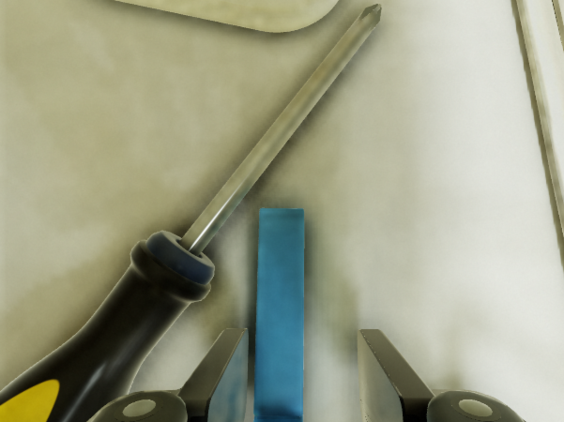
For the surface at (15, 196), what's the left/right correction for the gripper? I'd say 92 millimetres to the left.
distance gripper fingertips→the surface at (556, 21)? About 138 millimetres straight-line.
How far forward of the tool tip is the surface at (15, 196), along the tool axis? About 9 millimetres along the axis.
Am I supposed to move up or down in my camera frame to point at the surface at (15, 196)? Camera frame says up.
